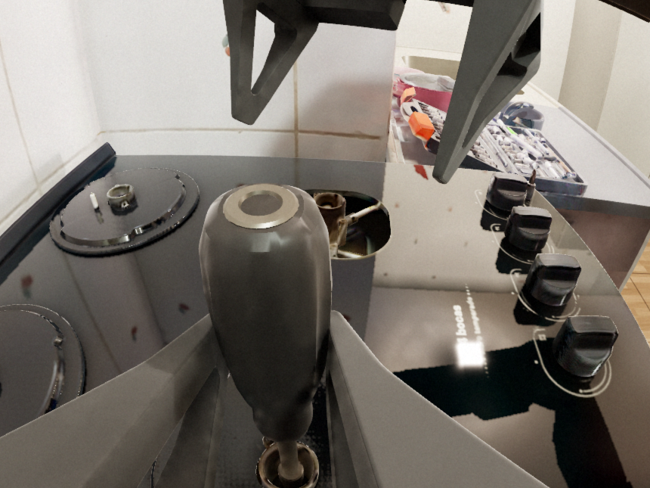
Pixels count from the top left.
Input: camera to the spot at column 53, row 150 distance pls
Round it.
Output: 46 cm
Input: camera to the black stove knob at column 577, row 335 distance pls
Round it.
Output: 21 cm
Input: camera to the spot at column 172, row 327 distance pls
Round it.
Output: 25 cm
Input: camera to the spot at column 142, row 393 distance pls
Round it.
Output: 5 cm
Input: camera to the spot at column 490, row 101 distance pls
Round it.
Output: 15 cm
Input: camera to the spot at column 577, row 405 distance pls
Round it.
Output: 20 cm
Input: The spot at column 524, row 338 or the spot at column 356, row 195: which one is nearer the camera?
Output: the spot at column 524, row 338
